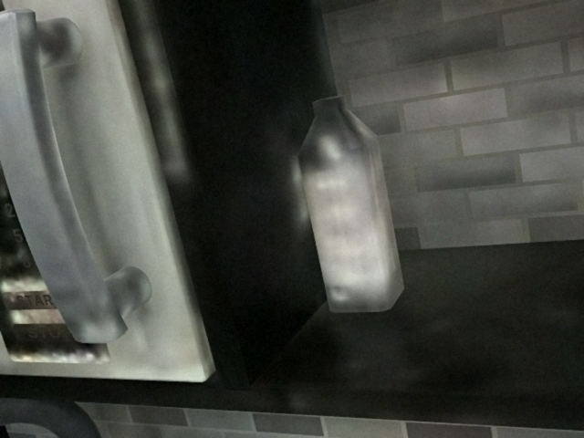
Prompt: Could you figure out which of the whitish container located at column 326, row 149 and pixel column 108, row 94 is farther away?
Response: the whitish container located at column 326, row 149

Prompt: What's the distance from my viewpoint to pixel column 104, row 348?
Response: 0.232m

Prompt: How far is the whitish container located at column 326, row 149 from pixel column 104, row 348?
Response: 0.104m

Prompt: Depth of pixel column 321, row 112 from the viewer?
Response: 0.239m

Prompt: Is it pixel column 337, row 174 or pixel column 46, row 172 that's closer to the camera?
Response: pixel column 46, row 172

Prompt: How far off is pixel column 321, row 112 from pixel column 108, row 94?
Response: 0.077m

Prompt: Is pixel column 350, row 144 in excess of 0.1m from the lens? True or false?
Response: true

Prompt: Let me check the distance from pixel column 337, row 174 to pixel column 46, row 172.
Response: 0.100m

